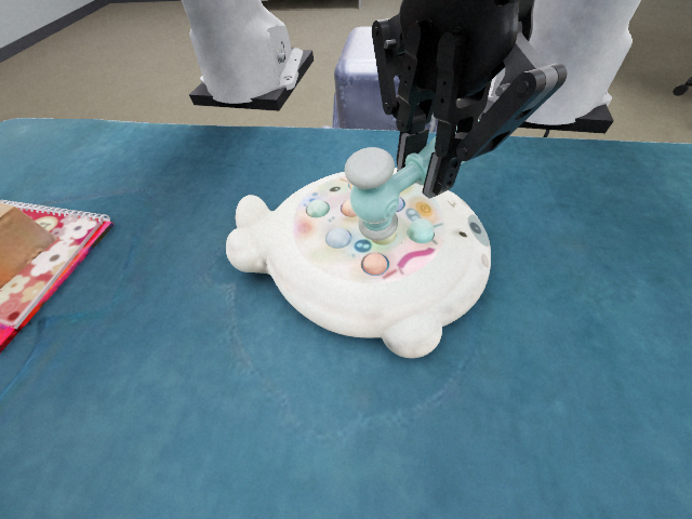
The camera is separated from the mint green toy hammer near (363,168) by 0.196 m.
In this image, the depth of pixel (615,418) is roughly 0.224 m.
Seen from the camera, the red spiral notebook near (79,237) lies at a depth of 0.357 m.
The mint green toy hammer near (363,168) and pixel (324,222) are 0.103 m apart.
Checking pixel (690,387) against pixel (657,506), the farther from the camera turns out to be pixel (690,387).
